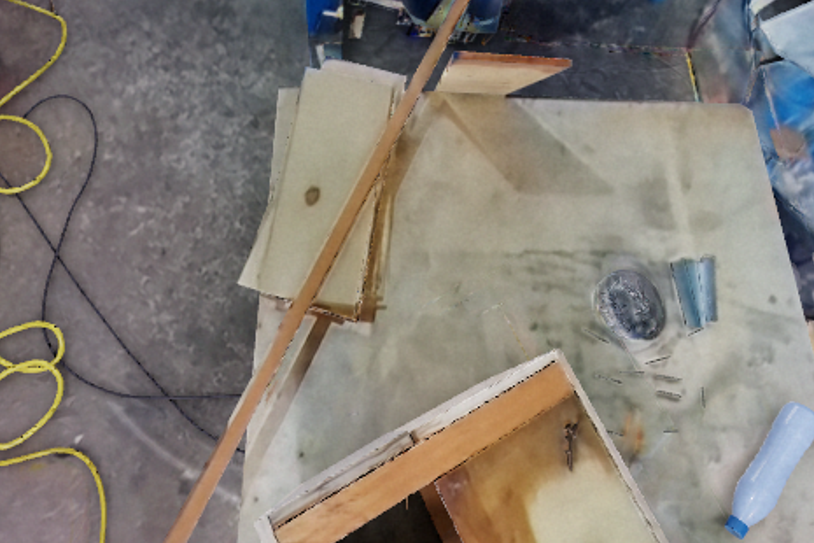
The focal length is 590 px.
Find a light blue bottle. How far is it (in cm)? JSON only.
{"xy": [758, 498], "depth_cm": 89.5}
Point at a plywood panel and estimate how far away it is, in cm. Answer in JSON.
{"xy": [335, 130], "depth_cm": 101.4}
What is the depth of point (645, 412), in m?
0.975
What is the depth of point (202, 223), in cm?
152.8
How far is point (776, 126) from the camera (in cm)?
176.8
